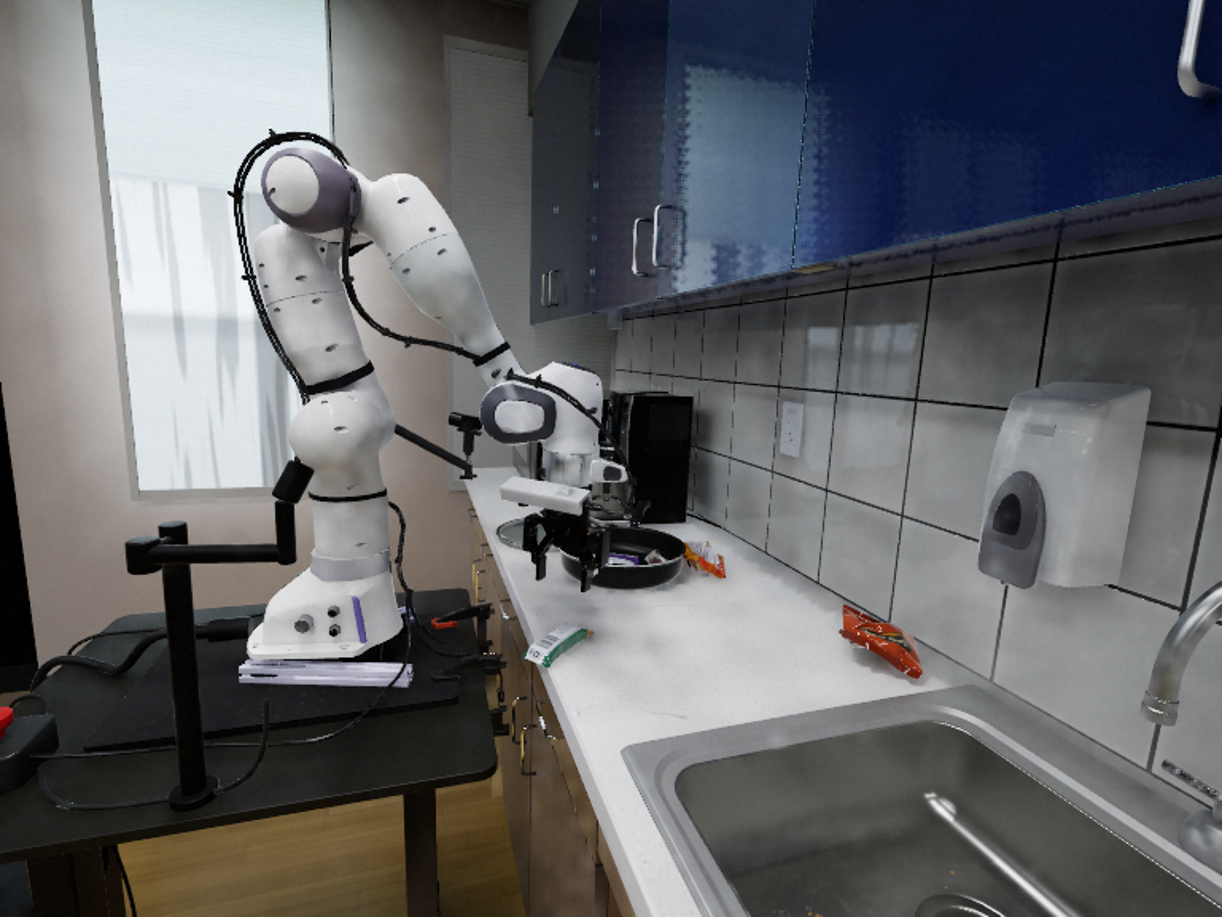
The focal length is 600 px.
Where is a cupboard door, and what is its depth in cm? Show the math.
Position in the image: (543, 241)
Edge pixels: (543, 322), (545, 70)
Size in pixels = √((545 - 543)² + (322 - 70)²) = 252 px
Real size ≈ 83.6 cm
Distance = focal length × real size / size in pixels = 600 × 83.6 / 252 = 199.0 cm
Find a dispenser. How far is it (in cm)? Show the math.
Position in the image: (1025, 529)
Edge pixels: (1006, 582), (1024, 471)
Size in pixels = √((1024 - 1006)² + (582 - 471)²) = 112 px
Real size ≈ 14.0 cm
Distance = focal length × real size / size in pixels = 600 × 14.0 / 112 = 75.0 cm
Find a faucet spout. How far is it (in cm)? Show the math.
Position in the image: (1173, 647)
Edge pixels: (1152, 722), (1209, 589)
Size in pixels = √((1209 - 1152)² + (722 - 589)²) = 145 px
Real size ≈ 11.2 cm
Distance = focal length × real size / size in pixels = 600 × 11.2 / 145 = 46.3 cm
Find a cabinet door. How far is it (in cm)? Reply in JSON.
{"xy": [551, 854], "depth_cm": 104.5}
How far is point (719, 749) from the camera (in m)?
0.718
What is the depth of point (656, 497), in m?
1.656
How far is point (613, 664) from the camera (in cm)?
90.4
